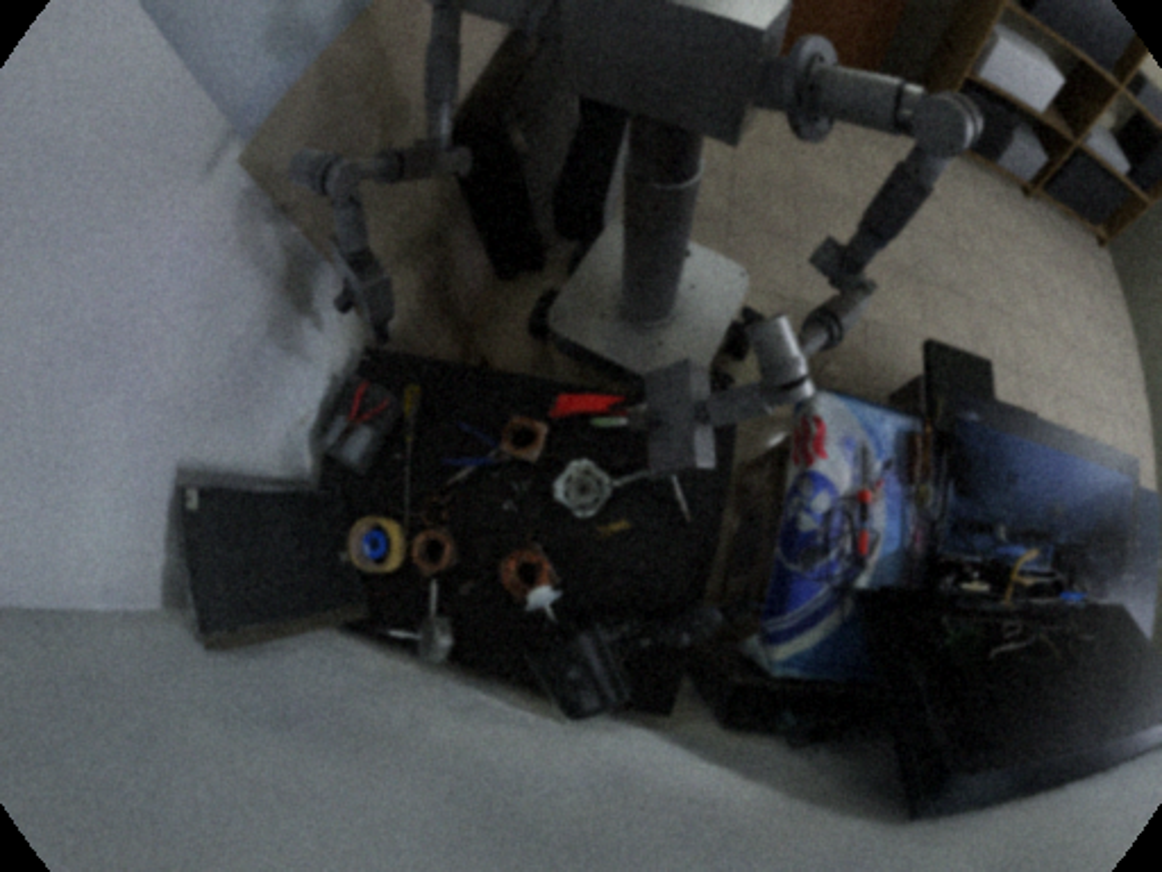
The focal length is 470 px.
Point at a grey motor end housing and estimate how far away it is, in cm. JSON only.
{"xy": [588, 466], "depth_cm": 79.8}
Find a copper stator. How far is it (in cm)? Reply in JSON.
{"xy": [507, 566], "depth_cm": 72.5}
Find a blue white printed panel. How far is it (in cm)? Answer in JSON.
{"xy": [824, 462], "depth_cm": 80.6}
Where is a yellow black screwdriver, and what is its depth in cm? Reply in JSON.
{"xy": [414, 409], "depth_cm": 83.3}
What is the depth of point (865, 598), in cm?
69.6
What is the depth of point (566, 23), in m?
0.506
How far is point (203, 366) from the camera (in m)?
0.544
